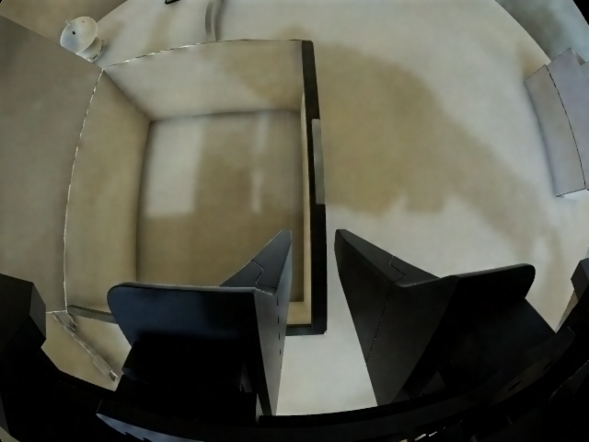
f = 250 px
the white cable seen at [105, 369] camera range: 14 centimeters.
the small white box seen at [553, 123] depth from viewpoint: 18 centimeters.
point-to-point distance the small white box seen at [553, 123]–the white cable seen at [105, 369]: 55 centimeters.
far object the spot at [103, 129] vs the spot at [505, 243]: The spot at [505, 243].
